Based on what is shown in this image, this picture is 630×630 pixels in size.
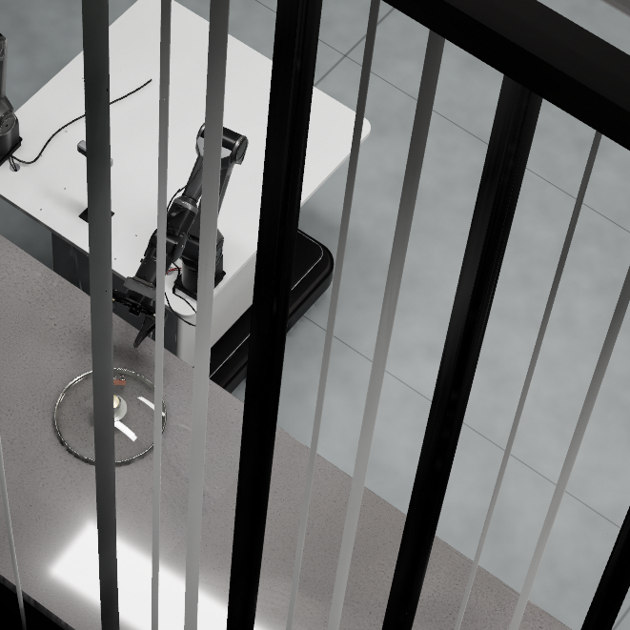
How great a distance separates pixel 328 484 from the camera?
447.5 cm

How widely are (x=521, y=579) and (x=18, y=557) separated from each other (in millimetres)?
1513

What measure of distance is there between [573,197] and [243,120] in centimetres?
127.6

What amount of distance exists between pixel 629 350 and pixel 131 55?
1569mm

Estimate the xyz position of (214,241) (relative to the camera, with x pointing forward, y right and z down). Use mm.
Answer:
(2834, -132, -96)

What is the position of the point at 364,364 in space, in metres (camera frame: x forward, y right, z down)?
(5.668, 0.130, 0.130)

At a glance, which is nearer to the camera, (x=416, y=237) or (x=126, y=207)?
(x=126, y=207)

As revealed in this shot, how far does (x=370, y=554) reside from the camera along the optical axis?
439.2 cm

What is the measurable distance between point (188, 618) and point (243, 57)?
1889 millimetres

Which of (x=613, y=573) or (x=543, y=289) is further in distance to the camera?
(x=543, y=289)

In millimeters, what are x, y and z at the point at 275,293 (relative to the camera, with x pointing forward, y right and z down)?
(2819, -51, -29)

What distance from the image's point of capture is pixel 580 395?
222.94 inches

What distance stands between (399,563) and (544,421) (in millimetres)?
2591

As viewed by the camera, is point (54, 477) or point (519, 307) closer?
point (54, 477)

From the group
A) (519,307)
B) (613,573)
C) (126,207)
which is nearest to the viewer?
(613,573)

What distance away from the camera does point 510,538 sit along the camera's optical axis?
541.2cm

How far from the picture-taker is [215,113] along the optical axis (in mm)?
2600

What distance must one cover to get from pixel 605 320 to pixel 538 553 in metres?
3.038

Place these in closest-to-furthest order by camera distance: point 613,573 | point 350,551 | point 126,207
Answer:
1. point 613,573
2. point 350,551
3. point 126,207

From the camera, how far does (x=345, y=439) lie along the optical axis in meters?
5.537

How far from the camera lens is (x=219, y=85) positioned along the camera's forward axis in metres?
2.561

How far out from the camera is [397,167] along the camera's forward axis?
604.0 centimetres

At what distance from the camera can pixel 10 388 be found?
454.9 centimetres
